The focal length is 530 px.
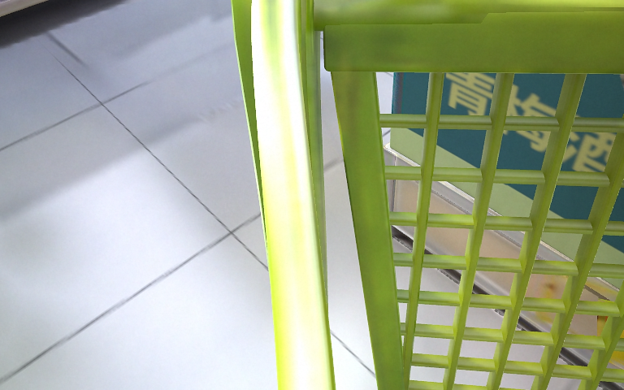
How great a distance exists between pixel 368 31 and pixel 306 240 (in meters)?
0.088

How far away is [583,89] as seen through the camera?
0.555m

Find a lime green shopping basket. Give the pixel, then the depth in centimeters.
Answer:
(421, 41), 17.5 centimeters

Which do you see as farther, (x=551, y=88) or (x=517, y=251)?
(x=517, y=251)

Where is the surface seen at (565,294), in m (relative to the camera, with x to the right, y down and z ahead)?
(0.115, 0.045, 0.241)

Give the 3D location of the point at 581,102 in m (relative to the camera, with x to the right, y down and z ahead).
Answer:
(0.285, -0.098, 0.565)

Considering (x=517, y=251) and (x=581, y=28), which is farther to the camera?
(x=517, y=251)

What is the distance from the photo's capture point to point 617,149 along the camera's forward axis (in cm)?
19.4

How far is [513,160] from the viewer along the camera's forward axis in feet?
2.225

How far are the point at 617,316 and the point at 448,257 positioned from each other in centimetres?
8.1

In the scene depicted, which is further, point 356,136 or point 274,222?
point 356,136

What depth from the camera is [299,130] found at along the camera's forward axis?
0.418 ft

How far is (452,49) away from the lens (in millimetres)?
175

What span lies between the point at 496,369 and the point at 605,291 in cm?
48.5

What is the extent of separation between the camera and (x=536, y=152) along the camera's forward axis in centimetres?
64.4

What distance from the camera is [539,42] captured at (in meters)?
0.170

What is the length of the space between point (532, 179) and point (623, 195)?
17.97 inches

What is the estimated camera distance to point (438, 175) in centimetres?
20.9
